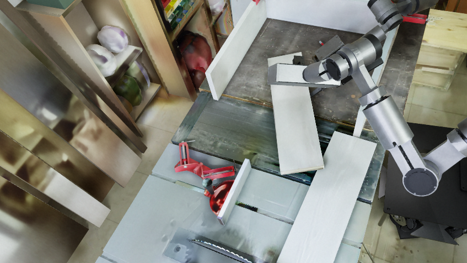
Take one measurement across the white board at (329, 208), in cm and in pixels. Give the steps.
Physical size ≈ 12.3 cm
Opposite edges: (304, 199), (350, 216)
Size in pixels = sqrt((350 - 304)^2 + (216 - 199)^2) = 49 px
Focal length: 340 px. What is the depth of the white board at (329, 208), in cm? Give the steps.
Distance = focal length * physical size / size in pixels = 340 * 12.3 / 49 = 85.3 cm
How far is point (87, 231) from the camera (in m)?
1.969
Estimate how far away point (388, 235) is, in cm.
170.5
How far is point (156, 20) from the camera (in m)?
1.866
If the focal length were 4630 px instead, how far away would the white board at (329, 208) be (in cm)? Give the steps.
Distance = focal length * physical size / size in pixels = 4630 * 12.3 / 49 = 1162.2 cm
